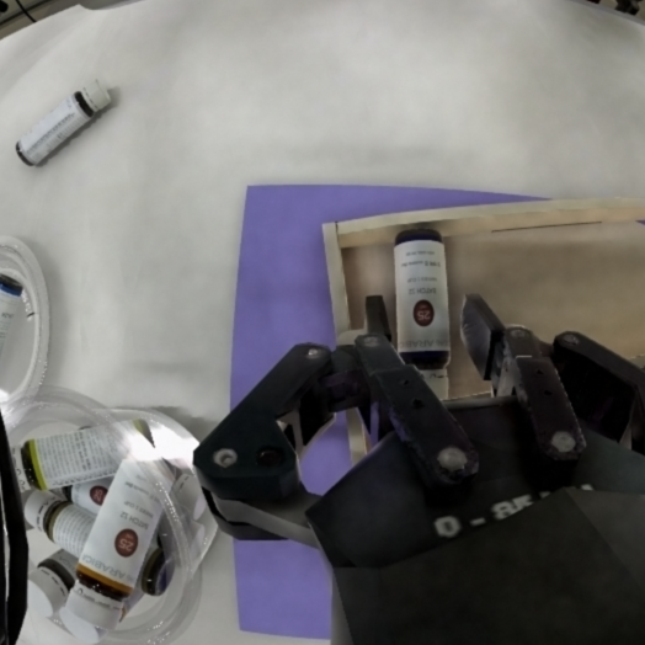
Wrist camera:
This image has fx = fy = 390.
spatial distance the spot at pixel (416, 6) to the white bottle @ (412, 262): 0.216m
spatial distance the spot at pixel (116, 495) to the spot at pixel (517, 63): 0.342m
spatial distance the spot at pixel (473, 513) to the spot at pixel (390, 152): 0.195m
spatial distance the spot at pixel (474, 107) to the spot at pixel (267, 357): 0.195m
